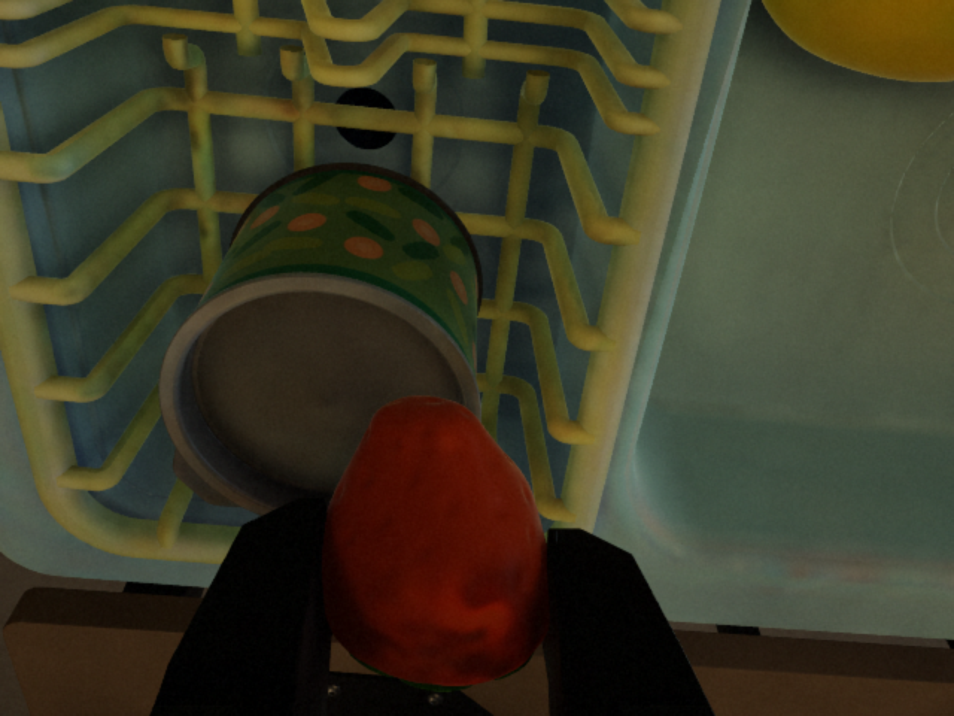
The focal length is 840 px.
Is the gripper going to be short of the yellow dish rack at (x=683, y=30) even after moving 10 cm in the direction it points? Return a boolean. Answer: false
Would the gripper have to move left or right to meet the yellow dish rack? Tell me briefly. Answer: Hmm, right.
